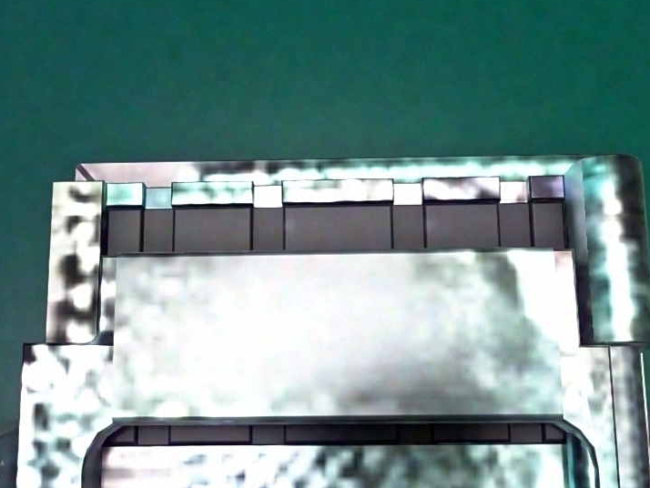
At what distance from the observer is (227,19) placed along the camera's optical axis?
0.559 ft

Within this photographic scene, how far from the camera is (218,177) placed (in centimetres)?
13.3

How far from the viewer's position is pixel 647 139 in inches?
6.43

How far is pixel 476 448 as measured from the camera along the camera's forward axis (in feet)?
0.383

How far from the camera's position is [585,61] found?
0.548 ft

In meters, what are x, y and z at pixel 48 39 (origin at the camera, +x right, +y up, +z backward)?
(-0.050, 0.037, -0.170)

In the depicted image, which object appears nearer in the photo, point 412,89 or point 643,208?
point 643,208

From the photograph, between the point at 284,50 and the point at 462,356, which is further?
the point at 284,50

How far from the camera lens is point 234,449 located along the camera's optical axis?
0.117 meters

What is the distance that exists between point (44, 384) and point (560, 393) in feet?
0.196

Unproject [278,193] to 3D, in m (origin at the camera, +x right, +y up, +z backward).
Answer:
(-0.006, 0.007, -0.125)

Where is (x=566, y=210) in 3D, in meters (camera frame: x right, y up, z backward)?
(0.031, 0.004, -0.122)

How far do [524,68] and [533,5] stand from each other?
0.012 m

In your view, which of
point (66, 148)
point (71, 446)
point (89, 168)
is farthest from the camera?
point (66, 148)

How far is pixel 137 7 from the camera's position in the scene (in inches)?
6.74

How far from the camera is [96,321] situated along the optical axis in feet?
0.386

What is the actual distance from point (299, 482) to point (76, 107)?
3.32 inches

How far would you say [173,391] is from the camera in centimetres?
10.9

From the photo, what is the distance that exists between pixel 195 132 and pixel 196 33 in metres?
0.019

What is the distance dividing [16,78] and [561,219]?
100 millimetres

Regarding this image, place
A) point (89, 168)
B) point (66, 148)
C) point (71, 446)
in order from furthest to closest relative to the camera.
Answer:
point (66, 148)
point (89, 168)
point (71, 446)

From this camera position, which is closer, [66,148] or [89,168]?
[89,168]

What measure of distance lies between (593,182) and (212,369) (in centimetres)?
5.1
